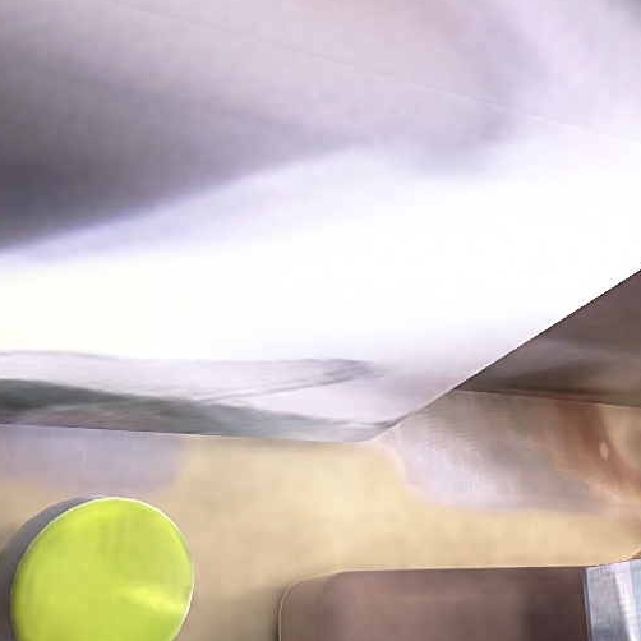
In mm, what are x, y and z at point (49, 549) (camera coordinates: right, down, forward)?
(-73, 63, 202)

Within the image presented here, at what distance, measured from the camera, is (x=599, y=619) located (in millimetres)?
291

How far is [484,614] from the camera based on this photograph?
0.34m

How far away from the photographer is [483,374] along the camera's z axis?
42.5cm

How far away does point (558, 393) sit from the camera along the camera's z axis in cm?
46.8

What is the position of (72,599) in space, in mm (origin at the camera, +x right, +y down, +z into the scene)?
(-66, 76, 200)

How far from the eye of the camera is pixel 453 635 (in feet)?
1.08

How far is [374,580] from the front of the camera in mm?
329

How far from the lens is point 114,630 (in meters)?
0.20

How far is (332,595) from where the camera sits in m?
0.32
